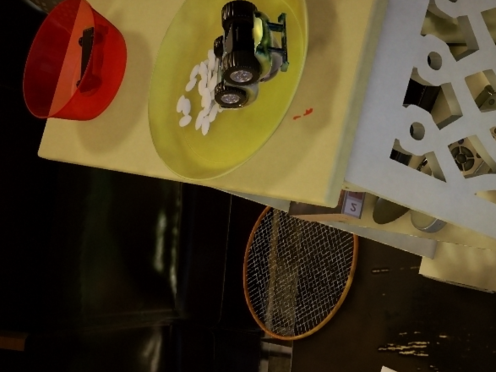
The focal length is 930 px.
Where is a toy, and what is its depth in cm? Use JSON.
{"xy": [239, 49], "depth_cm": 67.3}
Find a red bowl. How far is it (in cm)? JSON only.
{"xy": [43, 77], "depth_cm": 91.8}
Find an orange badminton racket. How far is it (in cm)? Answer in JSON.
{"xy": [318, 327], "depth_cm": 162.1}
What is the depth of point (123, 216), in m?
2.12
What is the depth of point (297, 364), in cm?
165.0
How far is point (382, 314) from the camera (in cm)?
154.4
